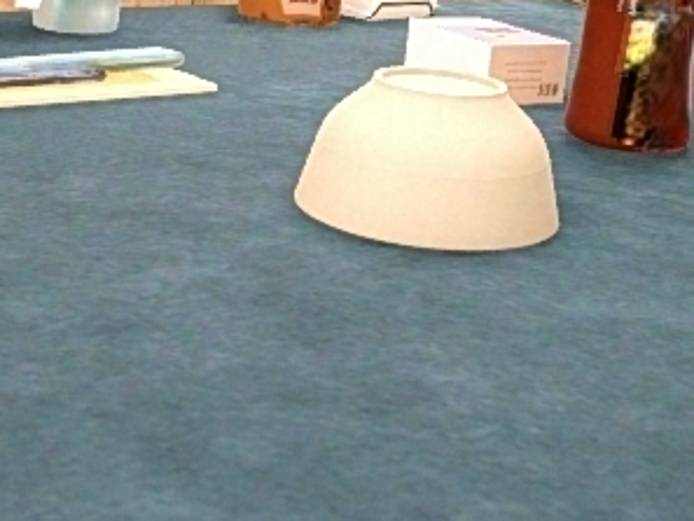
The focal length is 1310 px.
pixel (547, 80) behind pixel (258, 428) (depth) (m) = 0.446
lens-to-pale round container at (496, 164) distance (m) = 0.517
sensor-to-pixel (45, 66) distance (m) = 0.715
which farther pixel (169, 309) vs the honey bottle at (655, 29) = honey bottle at (655, 29)
pixel (99, 82) depth (from camera) (m) = 0.723
range to pixel (454, 316) (m) = 0.448
range to pixel (223, 227) (m) = 0.515
